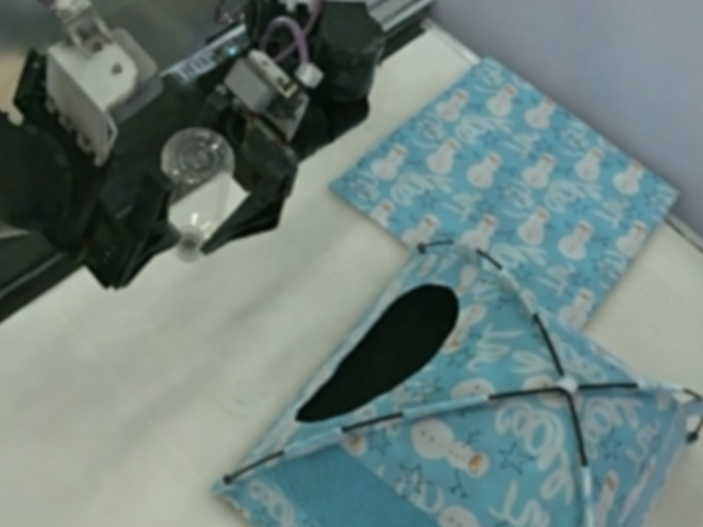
(1) The blue pet tent near x=504, y=464 is how far from the camera?
Solution: 676 millimetres.
(2) The blue patterned mat near x=520, y=148 is how far from the camera?
Solution: 1147 millimetres.
(3) Point x=523, y=221 is how far from the camera?
Solution: 1088 millimetres.
(4) Point x=5, y=364 is how far from the camera?
Solution: 850 millimetres.
(5) Point x=612, y=122 is how far from the camera?
Solution: 1190 millimetres.
(6) Point x=106, y=477 is how far from the camera?
Solution: 819 millimetres.
(7) Distance of point x=346, y=187 from the lens?
Solution: 1050 millimetres.
(8) Compare point x=633, y=362 with point x=338, y=17: which one is closer to the camera?
Solution: Point x=338, y=17.
